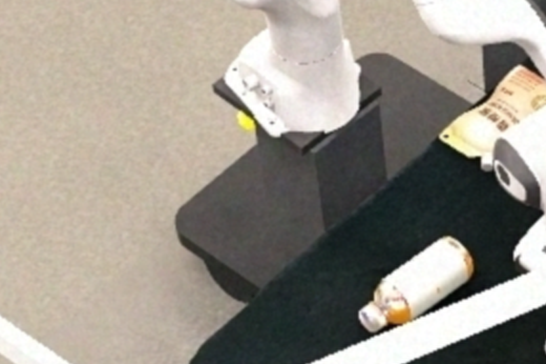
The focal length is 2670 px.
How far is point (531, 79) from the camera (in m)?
4.091
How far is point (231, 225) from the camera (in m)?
4.742
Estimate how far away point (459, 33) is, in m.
3.500
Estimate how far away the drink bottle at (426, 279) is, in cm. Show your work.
Real size ≈ 15.5 cm
Opposite edges: (382, 311), (467, 250)
Apparent size = √((467 - 382)² + (311 - 250)²) = 105 px
Distance = focal length · real size / apparent size = 2670 · 15.5 / 105 = 394.1 cm
